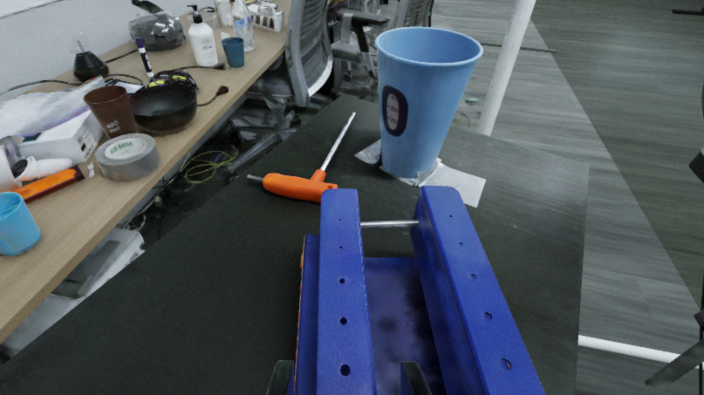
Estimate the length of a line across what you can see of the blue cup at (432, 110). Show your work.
True size ≈ 13.0 cm
Opposite edges: (428, 27), (435, 160)
Size in the image = √((435 - 428)² + (160 - 27)²) = 133 px
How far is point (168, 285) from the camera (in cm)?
27.0
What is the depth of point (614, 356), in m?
1.158
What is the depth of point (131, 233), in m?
1.148
